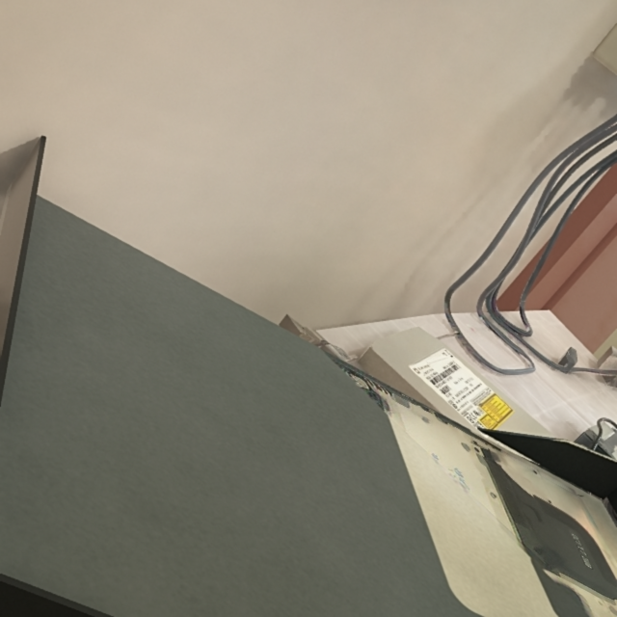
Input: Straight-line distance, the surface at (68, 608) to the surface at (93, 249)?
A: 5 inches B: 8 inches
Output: B
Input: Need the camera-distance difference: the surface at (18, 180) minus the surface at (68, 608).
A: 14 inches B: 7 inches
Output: B
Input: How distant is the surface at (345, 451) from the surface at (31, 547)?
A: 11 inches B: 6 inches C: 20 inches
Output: B
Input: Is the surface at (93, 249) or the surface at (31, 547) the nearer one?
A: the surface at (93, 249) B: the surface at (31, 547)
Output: B
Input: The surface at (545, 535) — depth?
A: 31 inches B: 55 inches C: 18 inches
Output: C
